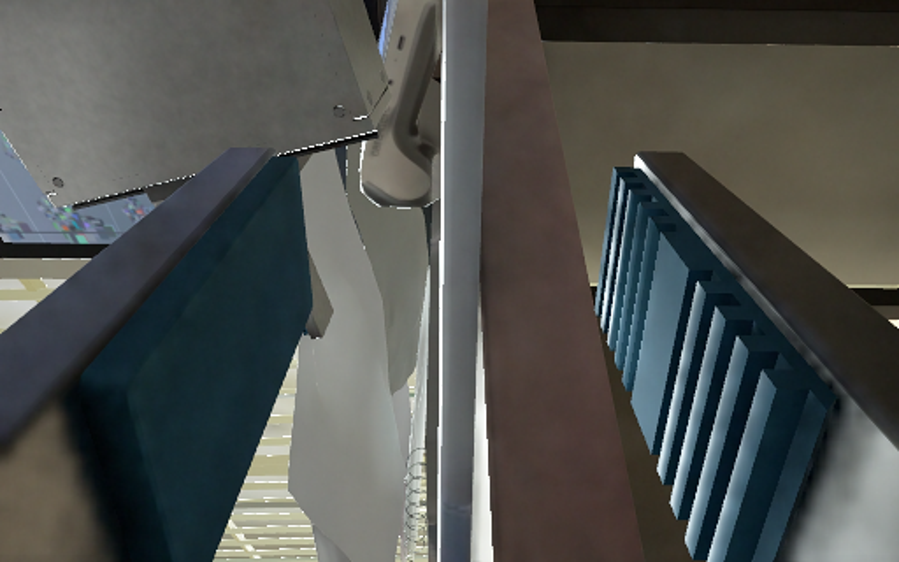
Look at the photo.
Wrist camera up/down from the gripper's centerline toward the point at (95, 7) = up
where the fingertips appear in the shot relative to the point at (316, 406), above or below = above
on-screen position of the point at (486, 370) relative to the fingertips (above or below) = below
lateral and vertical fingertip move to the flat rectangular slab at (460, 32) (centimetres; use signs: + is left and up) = -0.1, 2.0
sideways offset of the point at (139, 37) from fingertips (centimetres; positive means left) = 11.0
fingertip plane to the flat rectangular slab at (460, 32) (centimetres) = 5.0
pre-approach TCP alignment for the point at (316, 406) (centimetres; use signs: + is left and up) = 6.7, -16.6
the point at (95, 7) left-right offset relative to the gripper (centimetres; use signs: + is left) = 12.3
